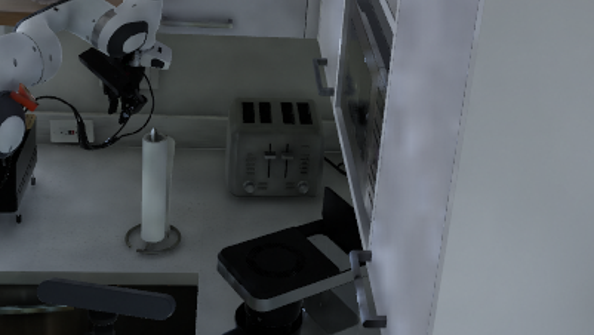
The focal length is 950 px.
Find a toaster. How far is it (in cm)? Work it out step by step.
Pixel: (285, 126)
Opposite edges: (273, 197), (275, 97)
Apparent size = sqrt((275 - 273)**2 + (197 - 97)**2) = 100 px
True size ~ 29.9 cm
Depth = focal length * true size / apparent size = 950 * 29.9 / 100 = 284.1 cm
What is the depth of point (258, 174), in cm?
260.9
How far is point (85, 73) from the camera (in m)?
2.77
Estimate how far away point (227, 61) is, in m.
2.80
